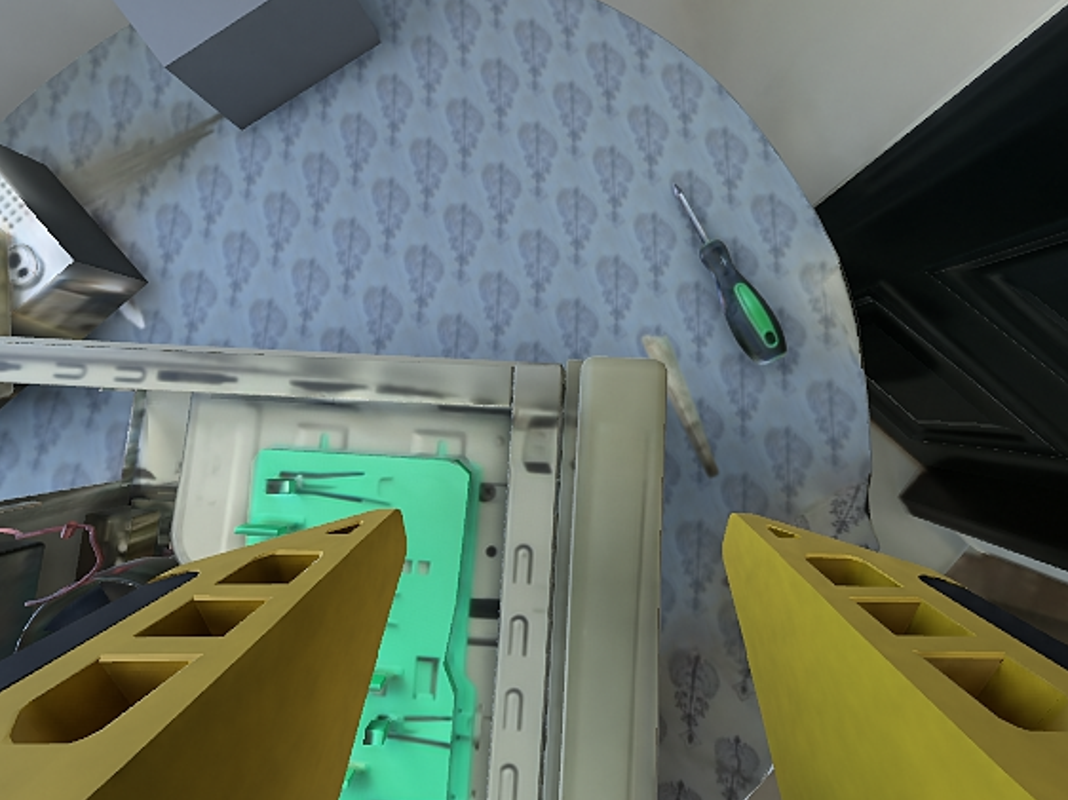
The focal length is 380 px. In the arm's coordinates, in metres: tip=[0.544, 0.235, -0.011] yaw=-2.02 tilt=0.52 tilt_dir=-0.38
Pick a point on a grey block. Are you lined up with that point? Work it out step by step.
Grey block: at (255, 16)
Spot straight below the gripper: (571, 484)
Gap right in the picture ≈ -0.247 m
Gap up in the picture ≈ 0.312 m
Picture right, in the arm's axes = (cos(yaw), sin(yaw)) = (cos(-2.02), sin(-2.02)) = (-0.434, -0.901)
Picture up, in the arm's axes = (-sin(yaw), cos(yaw)) = (0.901, -0.434)
Move = gap right × picture right + gap up × picture up = -0.247 × (-0.434, -0.901) + 0.312 × (0.901, -0.434) = (0.388, 0.087) m
Target = tip + move = (0.544, 0.235) + (0.388, 0.087) = (0.932, 0.322) m
Length of the move = √(0.388² + 0.087²) = 0.398 m
Lined up (within 0.02 m)? 0.398 ≥ 0.02, so no
